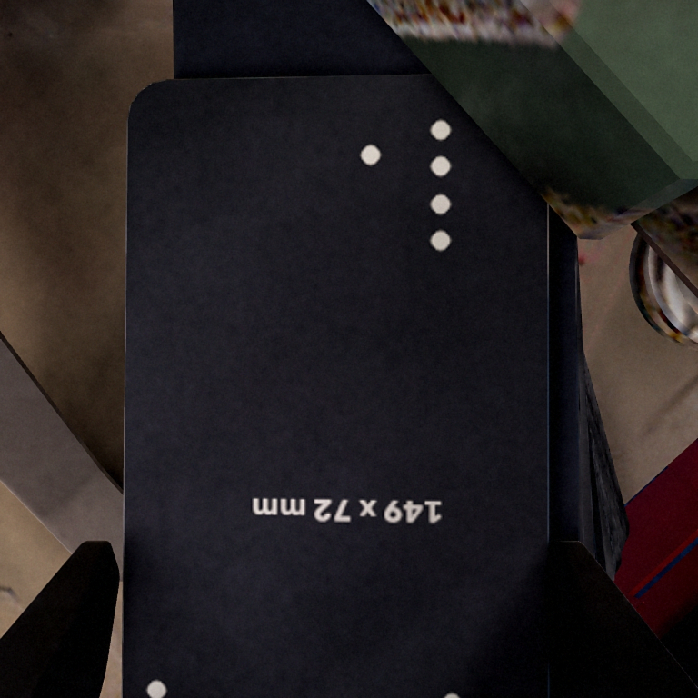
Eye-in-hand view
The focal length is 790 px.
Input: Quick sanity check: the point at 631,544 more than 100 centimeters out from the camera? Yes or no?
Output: No.
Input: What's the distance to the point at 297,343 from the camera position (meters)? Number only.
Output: 0.130
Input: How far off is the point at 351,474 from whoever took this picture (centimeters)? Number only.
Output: 12.9
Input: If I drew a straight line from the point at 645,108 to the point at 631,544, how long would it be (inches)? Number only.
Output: 29.1
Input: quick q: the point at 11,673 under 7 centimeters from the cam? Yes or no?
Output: No.
